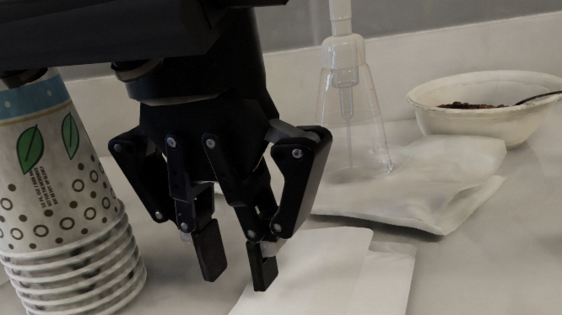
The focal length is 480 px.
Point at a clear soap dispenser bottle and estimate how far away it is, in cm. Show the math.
Pixel: (347, 93)
Opposite edges: (344, 68), (357, 182)
Apparent size = √((357 − 344)² + (182 − 68)²) = 115 px
True size ≈ 10.8 cm
Distance = focal length × true size / apparent size = 480 × 10.8 / 115 = 45.1 cm
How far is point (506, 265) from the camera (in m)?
0.322
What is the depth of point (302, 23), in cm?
58.5
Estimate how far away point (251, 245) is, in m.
0.276
